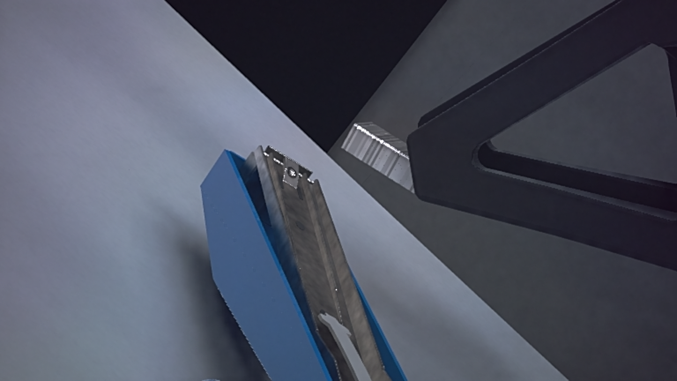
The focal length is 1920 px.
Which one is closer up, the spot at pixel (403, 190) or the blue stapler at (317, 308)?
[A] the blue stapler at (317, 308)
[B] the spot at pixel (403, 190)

[A]

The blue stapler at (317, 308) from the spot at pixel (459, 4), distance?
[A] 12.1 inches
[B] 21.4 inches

[A]

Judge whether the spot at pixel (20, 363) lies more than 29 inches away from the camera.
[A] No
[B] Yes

[A]

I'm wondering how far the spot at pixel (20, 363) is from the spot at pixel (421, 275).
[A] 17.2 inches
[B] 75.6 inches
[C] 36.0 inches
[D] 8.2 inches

[D]

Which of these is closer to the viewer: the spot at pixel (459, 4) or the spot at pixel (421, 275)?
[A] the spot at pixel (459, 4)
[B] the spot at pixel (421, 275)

[B]

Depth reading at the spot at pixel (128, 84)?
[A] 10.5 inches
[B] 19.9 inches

[B]

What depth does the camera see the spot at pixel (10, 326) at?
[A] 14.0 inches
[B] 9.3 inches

[A]

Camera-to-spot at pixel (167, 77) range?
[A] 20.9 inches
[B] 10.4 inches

[A]

